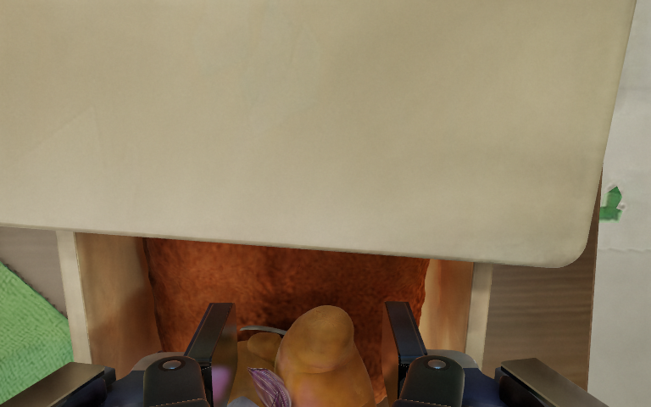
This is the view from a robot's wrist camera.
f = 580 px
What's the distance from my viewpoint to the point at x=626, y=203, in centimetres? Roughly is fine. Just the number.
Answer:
97
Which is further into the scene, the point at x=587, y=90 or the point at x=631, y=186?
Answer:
point at x=631, y=186
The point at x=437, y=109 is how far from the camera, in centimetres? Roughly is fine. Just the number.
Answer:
13
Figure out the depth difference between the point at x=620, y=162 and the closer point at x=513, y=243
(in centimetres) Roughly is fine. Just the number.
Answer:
82
